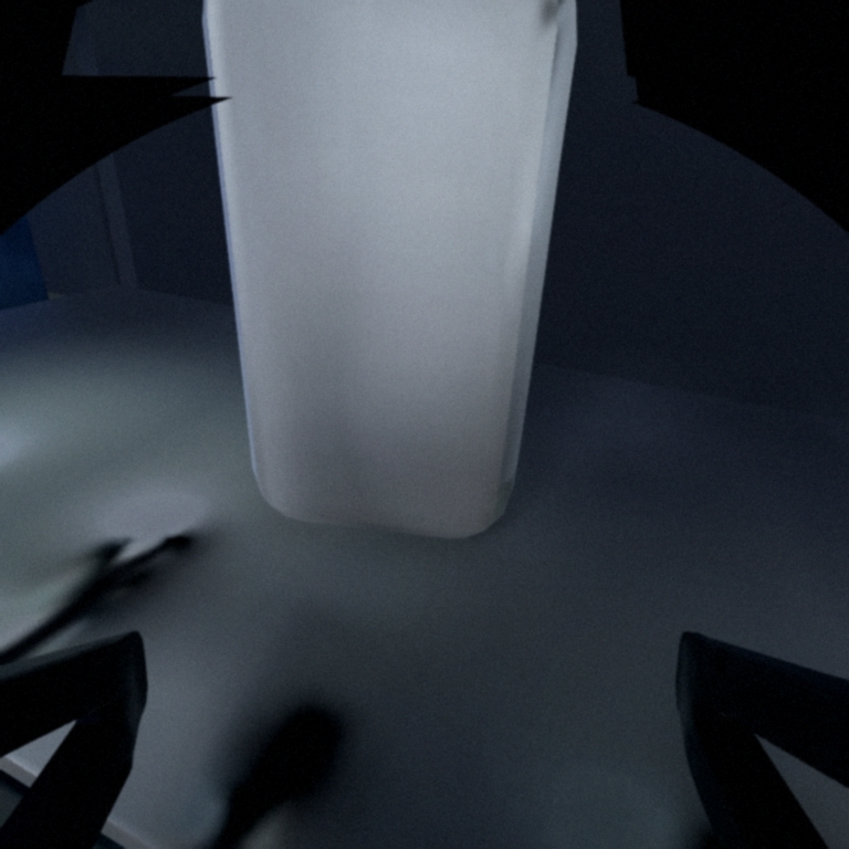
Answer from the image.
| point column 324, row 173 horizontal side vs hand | left |
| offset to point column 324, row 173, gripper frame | left: 2.0 centimeters, then up: 9.4 centimeters, then forward: 4.5 centimeters |
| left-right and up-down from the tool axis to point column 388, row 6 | left: 0.4 centimeters, then up: 12.3 centimeters |
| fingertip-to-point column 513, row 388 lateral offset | right: 2.8 centimeters |
